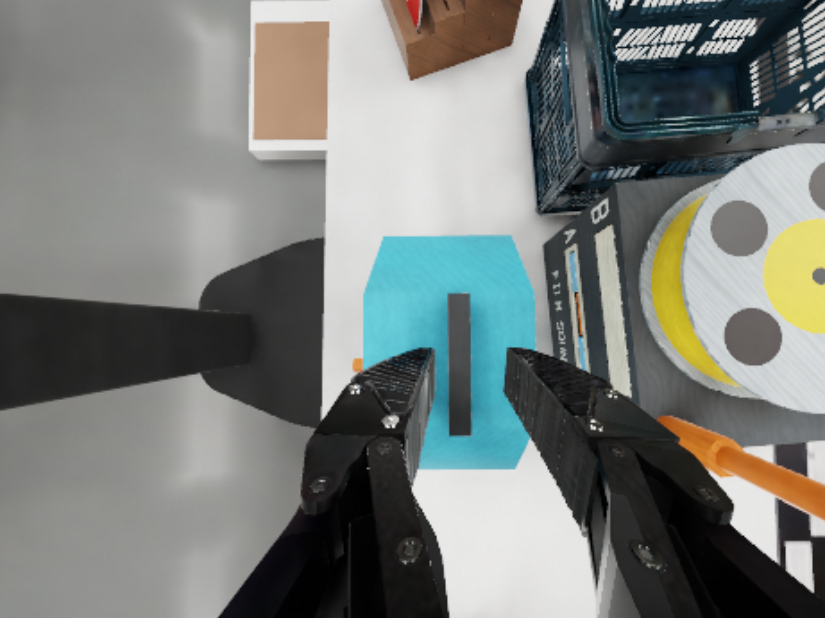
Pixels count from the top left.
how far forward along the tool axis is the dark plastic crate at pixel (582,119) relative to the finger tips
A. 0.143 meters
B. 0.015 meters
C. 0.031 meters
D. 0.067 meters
A

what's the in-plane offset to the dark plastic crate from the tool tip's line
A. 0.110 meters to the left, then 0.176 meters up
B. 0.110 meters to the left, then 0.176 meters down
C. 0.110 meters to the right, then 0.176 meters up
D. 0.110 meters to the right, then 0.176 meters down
C

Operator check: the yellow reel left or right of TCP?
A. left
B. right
B

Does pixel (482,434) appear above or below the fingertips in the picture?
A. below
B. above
A

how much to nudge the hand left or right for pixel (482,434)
0.012 meters to the right.

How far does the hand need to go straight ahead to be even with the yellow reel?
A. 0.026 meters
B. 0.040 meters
B

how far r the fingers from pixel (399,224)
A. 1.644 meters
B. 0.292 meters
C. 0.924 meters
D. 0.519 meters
B

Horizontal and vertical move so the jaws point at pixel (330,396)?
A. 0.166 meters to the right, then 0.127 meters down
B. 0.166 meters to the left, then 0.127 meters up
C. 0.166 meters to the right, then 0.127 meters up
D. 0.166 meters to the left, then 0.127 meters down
D

